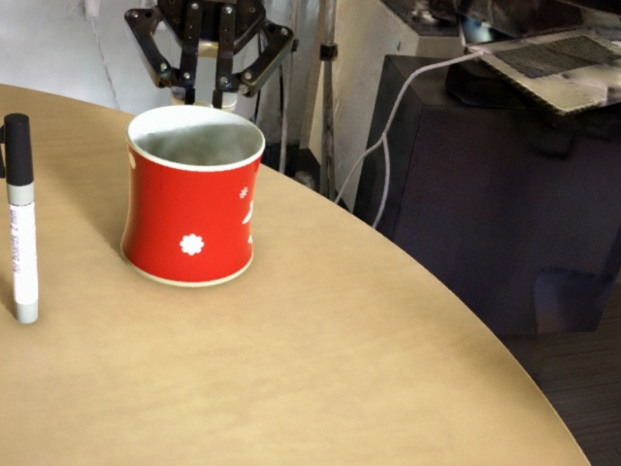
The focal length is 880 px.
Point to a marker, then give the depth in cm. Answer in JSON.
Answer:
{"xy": [26, 240], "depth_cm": 51.1}

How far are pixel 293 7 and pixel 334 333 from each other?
4.552 ft

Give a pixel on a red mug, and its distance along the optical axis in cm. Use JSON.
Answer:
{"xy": [195, 154], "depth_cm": 64.0}

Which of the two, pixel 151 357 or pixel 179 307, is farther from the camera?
pixel 179 307

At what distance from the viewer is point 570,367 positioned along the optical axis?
69.55 inches

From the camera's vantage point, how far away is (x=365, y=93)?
6.438 feet

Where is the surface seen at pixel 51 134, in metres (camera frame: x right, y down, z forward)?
(-0.221, -0.084, 0.756)

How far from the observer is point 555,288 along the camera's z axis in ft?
5.84

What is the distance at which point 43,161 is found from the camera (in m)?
0.71

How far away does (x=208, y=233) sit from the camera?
0.58 metres

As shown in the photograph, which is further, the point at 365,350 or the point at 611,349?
the point at 611,349

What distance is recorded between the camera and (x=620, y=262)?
177.9 cm

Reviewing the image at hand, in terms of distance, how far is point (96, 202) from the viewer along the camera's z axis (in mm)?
674

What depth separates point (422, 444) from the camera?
503 mm

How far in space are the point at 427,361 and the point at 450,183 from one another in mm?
1042

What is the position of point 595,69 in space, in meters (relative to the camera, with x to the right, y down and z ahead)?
(0.514, -0.295, 1.576)

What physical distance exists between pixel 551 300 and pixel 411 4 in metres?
0.67

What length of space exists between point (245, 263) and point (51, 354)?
15.4cm

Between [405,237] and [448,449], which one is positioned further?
[405,237]
